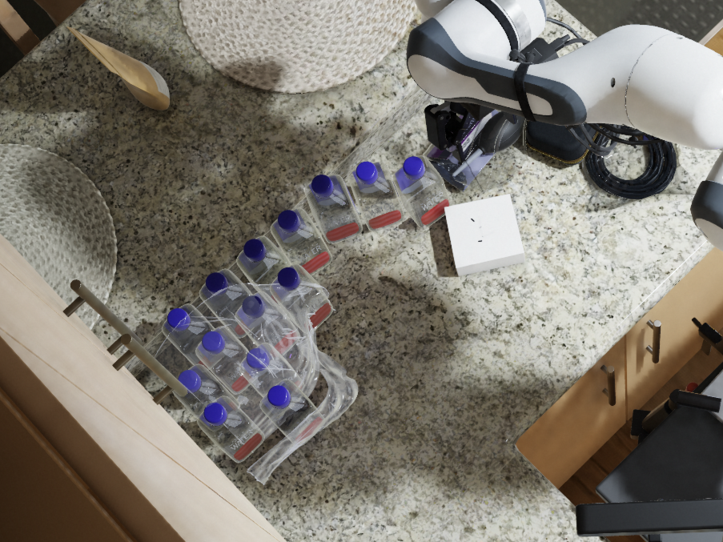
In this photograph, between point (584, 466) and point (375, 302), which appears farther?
point (584, 466)

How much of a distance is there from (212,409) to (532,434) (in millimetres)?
561

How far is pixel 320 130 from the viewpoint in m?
2.570

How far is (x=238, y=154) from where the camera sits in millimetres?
2579

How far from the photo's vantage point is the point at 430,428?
2.524 m

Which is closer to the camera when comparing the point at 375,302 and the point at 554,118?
the point at 554,118

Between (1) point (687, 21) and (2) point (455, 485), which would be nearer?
(2) point (455, 485)

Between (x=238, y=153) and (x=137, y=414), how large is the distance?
116.7 centimetres

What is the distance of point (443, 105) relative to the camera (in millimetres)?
2171

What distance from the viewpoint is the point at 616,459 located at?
3.322 meters

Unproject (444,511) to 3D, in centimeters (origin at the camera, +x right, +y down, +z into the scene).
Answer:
(12.2, 35.2, 248.3)

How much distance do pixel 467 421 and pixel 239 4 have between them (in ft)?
2.429

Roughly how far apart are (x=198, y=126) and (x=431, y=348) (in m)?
0.494

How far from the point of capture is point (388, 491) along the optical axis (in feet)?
8.219

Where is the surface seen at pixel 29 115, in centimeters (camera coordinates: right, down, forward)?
(-51.9, -24.3, 265.3)

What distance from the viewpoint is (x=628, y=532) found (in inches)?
74.66

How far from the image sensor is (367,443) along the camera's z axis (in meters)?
2.531
